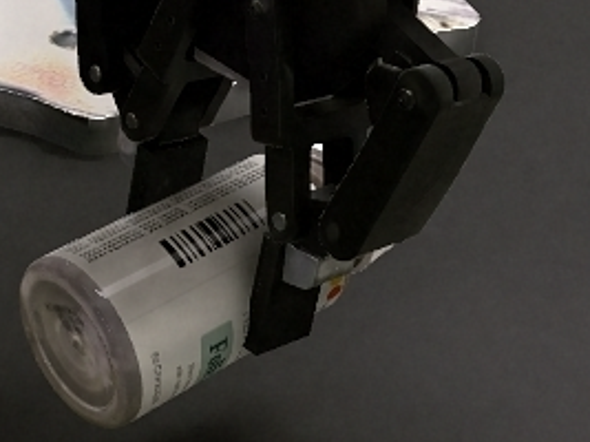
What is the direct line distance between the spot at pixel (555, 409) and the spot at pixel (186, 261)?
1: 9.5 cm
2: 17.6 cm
2
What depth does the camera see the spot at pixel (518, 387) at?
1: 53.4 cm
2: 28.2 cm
1
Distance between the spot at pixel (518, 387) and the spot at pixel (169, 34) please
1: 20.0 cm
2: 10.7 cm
1
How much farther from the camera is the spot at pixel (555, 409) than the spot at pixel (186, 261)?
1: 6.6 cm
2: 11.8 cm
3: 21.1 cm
2
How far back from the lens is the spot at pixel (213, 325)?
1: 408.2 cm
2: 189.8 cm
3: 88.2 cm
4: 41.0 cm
4
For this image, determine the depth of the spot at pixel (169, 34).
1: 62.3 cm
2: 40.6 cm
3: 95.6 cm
2
